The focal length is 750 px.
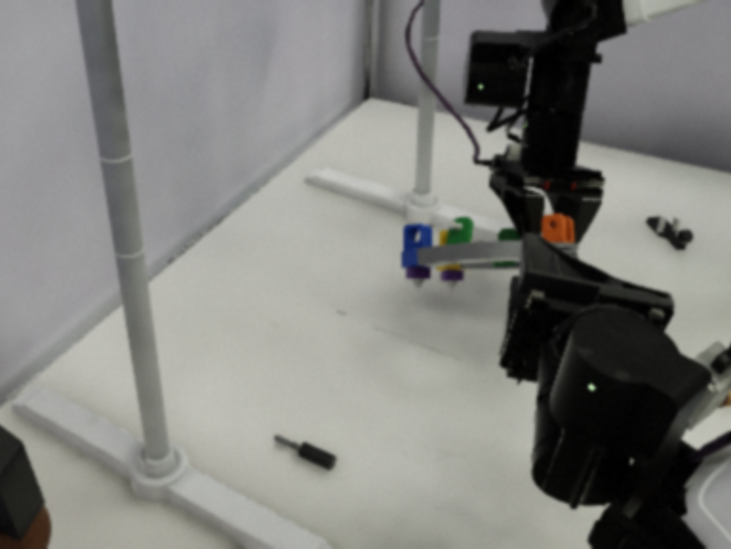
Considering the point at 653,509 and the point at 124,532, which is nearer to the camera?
the point at 653,509

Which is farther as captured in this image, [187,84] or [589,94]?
[589,94]

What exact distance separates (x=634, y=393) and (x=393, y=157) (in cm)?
81.6

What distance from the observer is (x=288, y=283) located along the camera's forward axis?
2.998 feet

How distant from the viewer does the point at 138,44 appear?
0.802 m

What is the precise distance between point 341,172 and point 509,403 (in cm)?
46.8

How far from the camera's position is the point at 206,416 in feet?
2.423

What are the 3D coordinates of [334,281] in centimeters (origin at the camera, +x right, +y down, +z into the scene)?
(-3.9, 0.8, 91.9)

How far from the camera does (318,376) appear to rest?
78.7 cm

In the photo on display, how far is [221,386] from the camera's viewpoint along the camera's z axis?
772 millimetres

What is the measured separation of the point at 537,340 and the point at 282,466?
0.925ft

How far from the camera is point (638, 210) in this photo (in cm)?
106.2

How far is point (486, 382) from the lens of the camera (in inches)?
31.02

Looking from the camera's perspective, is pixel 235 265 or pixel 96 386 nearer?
pixel 96 386

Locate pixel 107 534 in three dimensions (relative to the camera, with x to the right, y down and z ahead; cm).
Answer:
(-22.0, 22.2, 62.9)

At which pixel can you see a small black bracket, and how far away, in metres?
[686, 237], 0.967 metres

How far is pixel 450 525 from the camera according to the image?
649mm

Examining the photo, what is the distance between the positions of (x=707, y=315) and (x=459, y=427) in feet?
1.142
